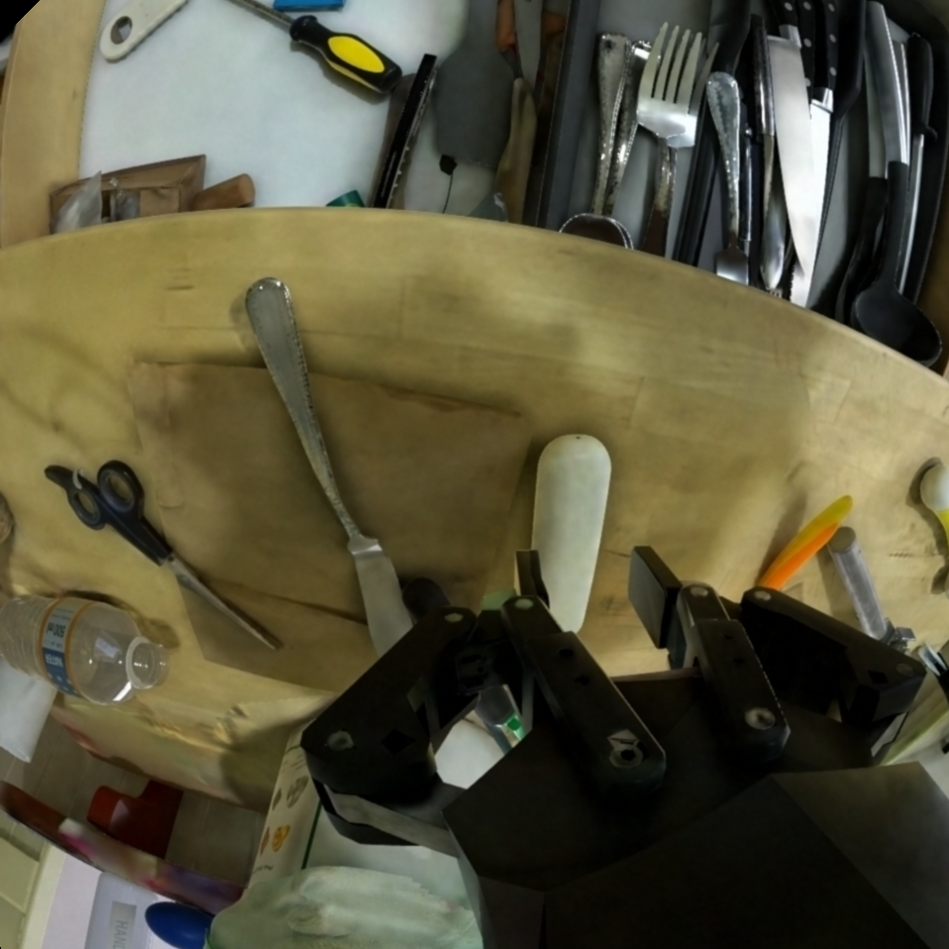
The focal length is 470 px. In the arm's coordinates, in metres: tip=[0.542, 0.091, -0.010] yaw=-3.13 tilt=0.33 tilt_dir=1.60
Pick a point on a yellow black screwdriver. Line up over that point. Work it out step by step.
Yellow black screwdriver: at (350, 48)
Spot straight below the gripper: (571, 534)
Gap right in the picture ≈ -0.121 m
Gap up in the picture ≈ 0.247 m
Picture right, in the arm's axes = (cos(yaw), sin(yaw)) = (cos(-3.13), sin(-3.13)) = (-1.000, -0.012)
Picture up, in the arm's axes = (-sin(yaw), cos(yaw)) = (0.012, -1.000)
Move = gap right * picture right + gap up * picture up = -0.121 * (-1.000, -0.012) + 0.247 * (0.012, -1.000) = (0.124, -0.246) m
Target = tip + move = (0.542, 0.091) + (0.124, -0.246) = (0.666, -0.155) m
Distance to move = sqrt(0.124^2 + (-0.246)^2) = 0.275 m
Lined up already (within 0.02 m)? 0.275 >= 0.02, so no
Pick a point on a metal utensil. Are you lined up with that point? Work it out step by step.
Metal utensil: at (278, 329)
Spot straight below the gripper: (571, 534)
Gap right in the picture ≈ -0.107 m
Gap up in the picture ≈ 0.083 m
Picture right, in the arm's axes = (cos(yaw), sin(yaw)) = (cos(-3.13), sin(-3.13)) = (-1.000, -0.012)
Picture up, in the arm's axes = (-sin(yaw), cos(yaw)) = (0.012, -1.000)
Move = gap right * picture right + gap up * picture up = -0.107 * (-1.000, -0.012) + 0.083 * (0.012, -1.000) = (0.108, -0.082) m
Target = tip + move = (0.542, 0.091) + (0.108, -0.082) = (0.650, 0.009) m
Distance to move = sqrt(0.108^2 + (-0.082)^2) = 0.136 m
Lined up (within 0.02 m)? 0.136 >= 0.02, so no
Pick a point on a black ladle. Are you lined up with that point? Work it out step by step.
Black ladle: at (902, 323)
Spot straight below the gripper: (571, 534)
Gap right in the picture ≈ 0.316 m
Gap up in the picture ≈ 0.085 m
Picture right, in the arm's axes = (cos(yaw), sin(yaw)) = (cos(-3.13), sin(-3.13)) = (-1.000, -0.012)
Picture up, in the arm's axes = (-sin(yaw), cos(yaw)) = (0.012, -1.000)
Move = gap right * picture right + gap up * picture up = 0.316 * (-1.000, -0.012) + 0.085 * (0.012, -1.000) = (-0.315, -0.089) m
Target = tip + move = (0.542, 0.091) + (-0.315, -0.089) = (0.227, 0.002) m
Distance to move = sqrt((-0.315)^2 + (-0.089)^2) = 0.327 m
Lined up (within 0.02 m)? 0.327 >= 0.02, so no
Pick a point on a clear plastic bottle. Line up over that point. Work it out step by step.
Clear plastic bottle: at (55, 642)
Spot straight below the gripper: (571, 534)
Gap right in the picture ≈ -0.297 m
Gap up in the picture ≈ -0.058 m
Picture right, in the arm's axes = (cos(yaw), sin(yaw)) = (cos(-3.13), sin(-3.13)) = (-1.000, -0.012)
Picture up, in the arm's axes = (-sin(yaw), cos(yaw)) = (0.012, -1.000)
Move = gap right * picture right + gap up * picture up = -0.297 * (-1.000, -0.012) + (-0.058) * (0.012, -1.000) = (0.296, 0.062) m
Target = tip + move = (0.542, 0.091) + (0.296, 0.062) = (0.838, 0.153) m
Distance to move = sqrt(0.296^2 + 0.062^2) = 0.302 m
Lined up already (within 0.02 m)? 0.302 >= 0.02, so no
